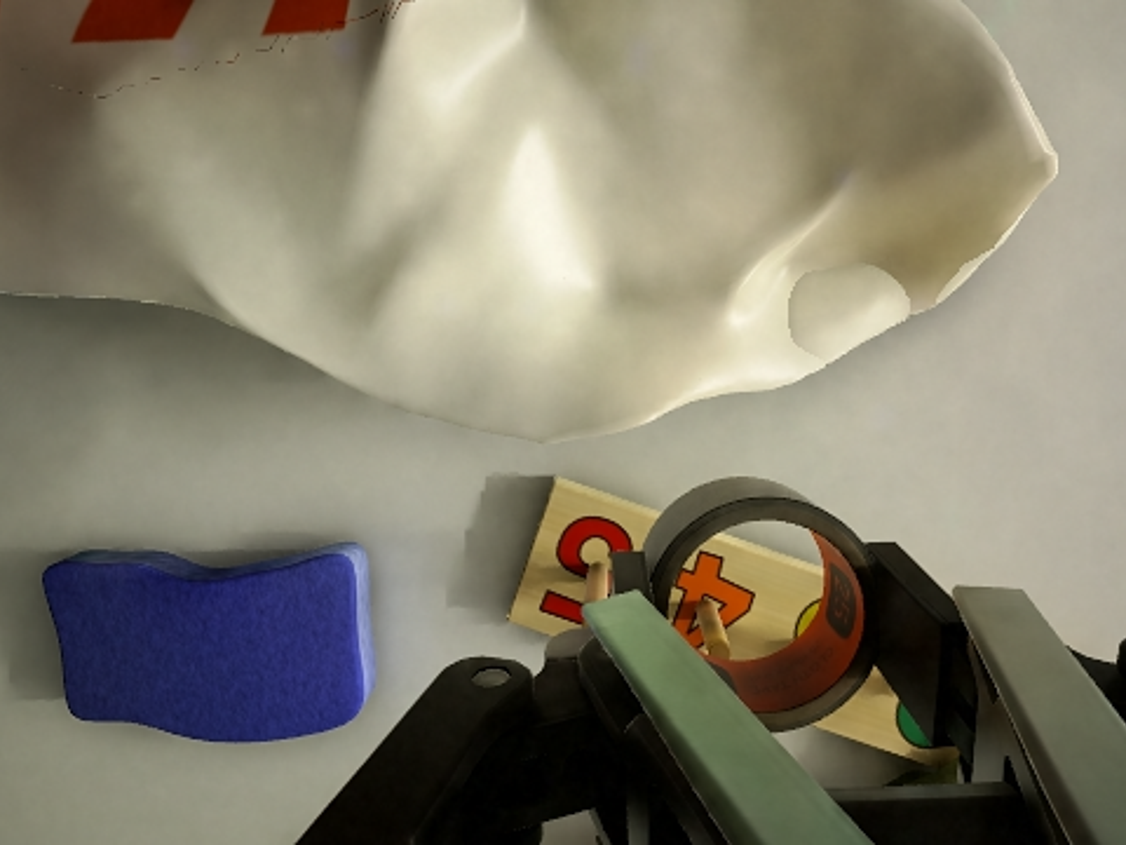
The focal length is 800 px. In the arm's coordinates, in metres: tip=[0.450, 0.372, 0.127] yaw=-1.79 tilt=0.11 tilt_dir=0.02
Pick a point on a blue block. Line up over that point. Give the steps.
Blue block: at (277, 667)
Spot straight below the gripper: (688, 468)
Error right in the picture ≈ -0.153 m
Error up in the picture ≈ -0.064 m
Picture right, in the arm's axes = (cos(yaw), sin(yaw)) = (cos(-1.79), sin(-1.79)) = (-0.217, -0.976)
Picture up, in the arm's axes = (-sin(yaw), cos(yaw)) = (0.976, -0.217)
Move = error right × picture right + error up × picture up = -0.153 × (-0.217, -0.976) + (-0.064) × (0.976, -0.217) = (-0.029, 0.163) m
Goal = tip + move = (0.450, 0.372) + (-0.029, 0.163) = (0.421, 0.535) m
Distance to move = √((-0.029)² + 0.163²) = 0.166 m
Lined up to begin with (within 0.02 m)? 0.166 ≥ 0.02, so no
